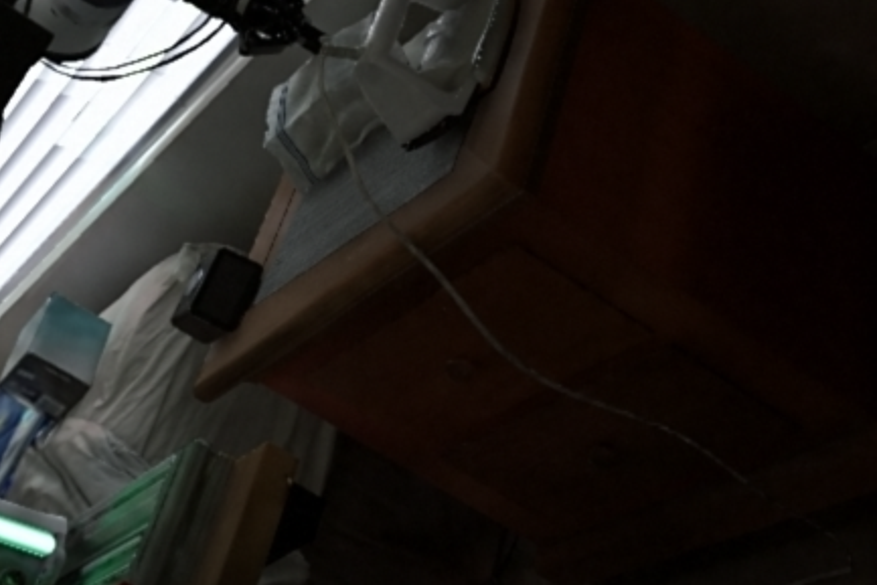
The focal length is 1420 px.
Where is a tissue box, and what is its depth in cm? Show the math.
Location: (69, 330)
Opposite edges: (30, 408), (84, 307)
Size in pixels = sqrt((84 - 30)^2 + (408 - 307)^2) = 115 px
Actual size ≈ 16.9 cm
Depth = focal length * actual size / size in pixels = 1420 * 16.9 / 115 = 208.7 cm
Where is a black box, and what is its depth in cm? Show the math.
Location: (223, 292)
Opposite edges: (196, 339), (239, 253)
Size in pixels = sqrt((239 - 196)^2 + (339 - 253)^2) = 96 px
Actual size ≈ 12.2 cm
Depth = focal length * actual size / size in pixels = 1420 * 12.2 / 96 = 180.5 cm
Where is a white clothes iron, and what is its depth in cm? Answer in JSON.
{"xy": [456, 55], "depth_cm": 143.7}
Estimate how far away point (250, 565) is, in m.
1.051
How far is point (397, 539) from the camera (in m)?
2.102
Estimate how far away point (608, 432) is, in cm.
160.7
